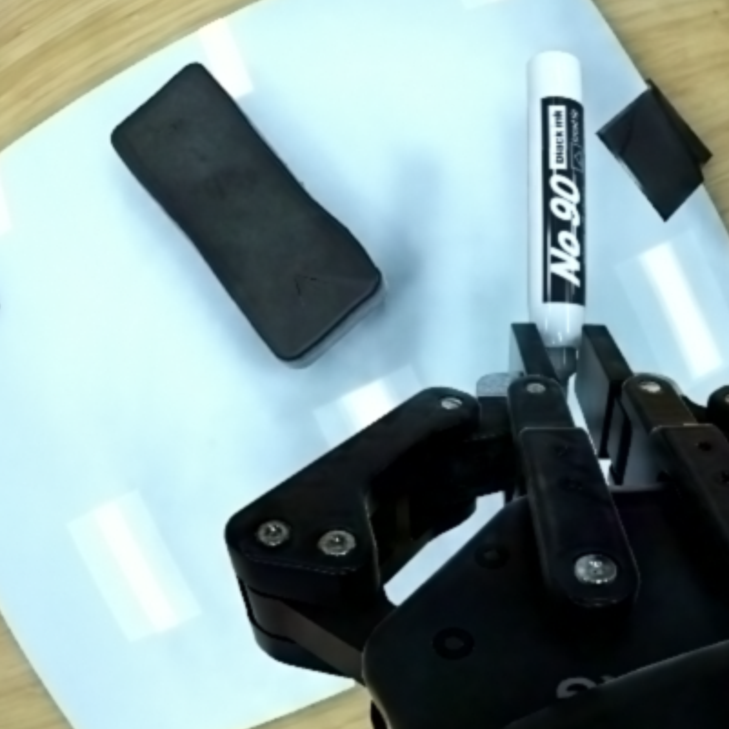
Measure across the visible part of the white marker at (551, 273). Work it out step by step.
Real span ≈ 1.6 cm
Opposite edges: (529, 274), (585, 273)
Apparent span = √((585 − 529)² + (274 − 273)²) = 56 px
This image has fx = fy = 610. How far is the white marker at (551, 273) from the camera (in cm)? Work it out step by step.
Depth = focal length × real span ÷ apparent span = 610 × 1.6 ÷ 56 = 17.4 cm
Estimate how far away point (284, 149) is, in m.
0.240
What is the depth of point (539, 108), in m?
0.171
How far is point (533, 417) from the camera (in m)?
0.114
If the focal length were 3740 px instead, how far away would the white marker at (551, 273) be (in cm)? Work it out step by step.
Depth = focal length × real span ÷ apparent span = 3740 × 1.6 ÷ 56 = 106.9 cm
